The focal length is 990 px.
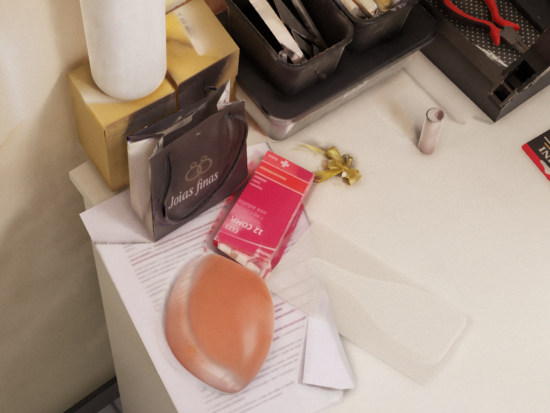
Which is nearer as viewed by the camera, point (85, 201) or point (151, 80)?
point (151, 80)

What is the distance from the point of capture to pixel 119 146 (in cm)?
97.2

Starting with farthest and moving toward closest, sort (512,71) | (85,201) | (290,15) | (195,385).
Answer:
1. (85,201)
2. (290,15)
3. (195,385)
4. (512,71)

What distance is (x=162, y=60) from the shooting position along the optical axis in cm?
92.3

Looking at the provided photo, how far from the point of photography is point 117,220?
1.024 metres

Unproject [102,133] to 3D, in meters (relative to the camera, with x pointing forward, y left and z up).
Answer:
(0.941, 0.164, 0.069)

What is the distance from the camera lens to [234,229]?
1015mm

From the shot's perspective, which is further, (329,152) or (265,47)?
(329,152)

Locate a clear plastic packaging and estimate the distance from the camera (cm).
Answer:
(427, 327), 98.3 cm

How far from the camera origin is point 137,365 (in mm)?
1427

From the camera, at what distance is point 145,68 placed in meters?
0.905

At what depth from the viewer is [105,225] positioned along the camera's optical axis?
102.1 centimetres

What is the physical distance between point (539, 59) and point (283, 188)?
0.304 metres

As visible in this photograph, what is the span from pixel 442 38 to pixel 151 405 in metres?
0.750

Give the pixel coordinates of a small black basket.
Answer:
(276, 69)

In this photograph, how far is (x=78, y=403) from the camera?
177.7 centimetres

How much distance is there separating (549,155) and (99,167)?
493mm

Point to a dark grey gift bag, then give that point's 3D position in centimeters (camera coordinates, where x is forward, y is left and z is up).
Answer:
[209,146], at (96.1, 6.3, 5.8)

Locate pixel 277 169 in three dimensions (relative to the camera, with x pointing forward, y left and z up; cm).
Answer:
(104.8, -0.3, 3.9)

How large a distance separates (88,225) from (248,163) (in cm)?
18.3
